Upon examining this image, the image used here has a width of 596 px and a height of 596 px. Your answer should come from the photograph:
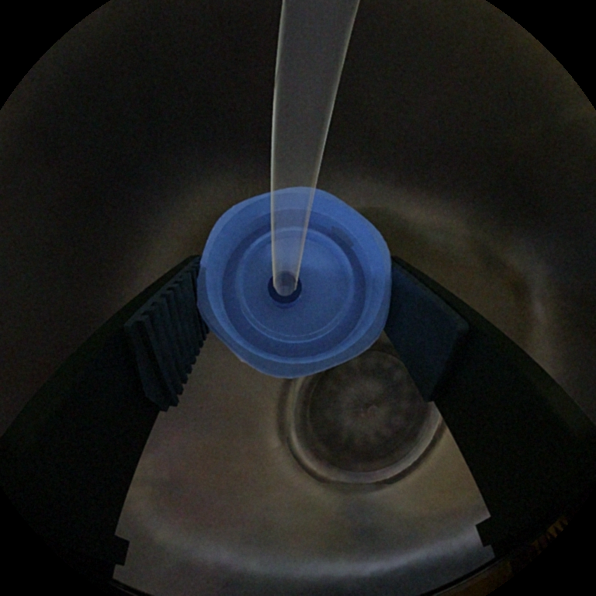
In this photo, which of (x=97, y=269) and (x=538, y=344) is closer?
(x=97, y=269)

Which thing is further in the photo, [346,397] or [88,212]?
[346,397]

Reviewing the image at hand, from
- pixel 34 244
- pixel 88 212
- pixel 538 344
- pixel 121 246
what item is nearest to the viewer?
pixel 34 244

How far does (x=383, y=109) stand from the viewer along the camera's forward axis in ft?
0.270

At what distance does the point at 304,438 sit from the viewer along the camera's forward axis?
12.7 cm

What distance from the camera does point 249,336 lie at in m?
0.082

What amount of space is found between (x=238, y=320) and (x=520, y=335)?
20.3cm

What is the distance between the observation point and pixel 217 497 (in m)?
0.108

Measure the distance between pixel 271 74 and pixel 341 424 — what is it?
0.199 metres

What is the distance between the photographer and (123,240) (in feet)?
0.320

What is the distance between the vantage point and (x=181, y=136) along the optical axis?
89 mm

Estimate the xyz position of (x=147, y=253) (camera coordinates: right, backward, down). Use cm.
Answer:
(-8.4, -11.5, -2.5)

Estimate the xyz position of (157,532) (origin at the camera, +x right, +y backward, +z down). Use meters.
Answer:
(-0.091, -0.085, 0.153)

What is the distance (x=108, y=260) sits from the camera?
9.1 centimetres

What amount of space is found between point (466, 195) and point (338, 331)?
0.120 metres

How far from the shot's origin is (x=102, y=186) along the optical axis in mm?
75

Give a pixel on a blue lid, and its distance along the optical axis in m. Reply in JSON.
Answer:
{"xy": [278, 281], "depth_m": 0.068}

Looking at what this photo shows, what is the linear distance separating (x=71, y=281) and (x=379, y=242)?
0.124m
